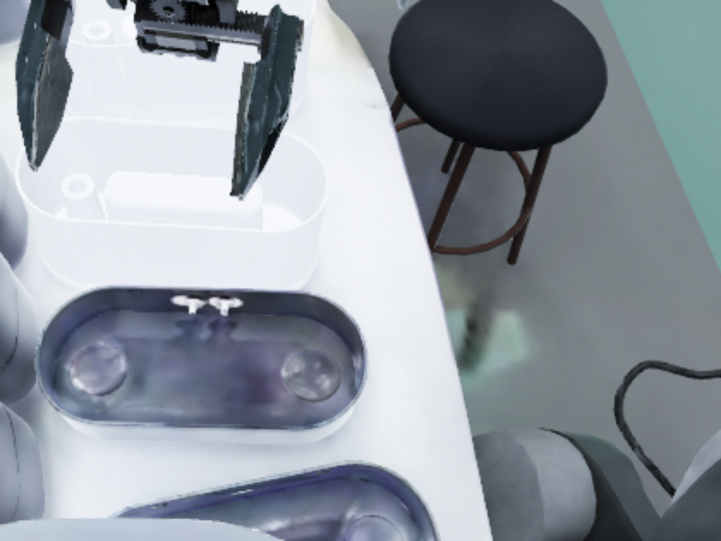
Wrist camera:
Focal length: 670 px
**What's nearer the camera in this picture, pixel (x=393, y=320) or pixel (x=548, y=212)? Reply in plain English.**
Looking at pixel (x=393, y=320) and pixel (x=548, y=212), what sits nearer the lens is pixel (x=393, y=320).

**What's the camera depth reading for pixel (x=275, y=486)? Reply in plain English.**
The camera is separated from pixel (x=275, y=486) by 0.34 metres.

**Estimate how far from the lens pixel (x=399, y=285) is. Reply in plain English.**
Pixel (x=399, y=285) has a depth from the camera of 0.43 metres.

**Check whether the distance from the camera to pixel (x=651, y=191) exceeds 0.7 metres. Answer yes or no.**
yes

